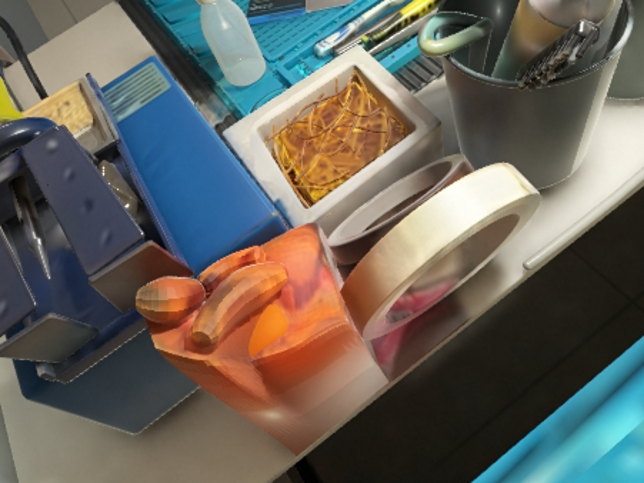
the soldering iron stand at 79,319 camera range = 25.8 centimeters
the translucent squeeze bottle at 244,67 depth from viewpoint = 43.8 centimeters
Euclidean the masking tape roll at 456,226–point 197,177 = 13.9 centimeters
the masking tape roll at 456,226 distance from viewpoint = 23.4 centimeters
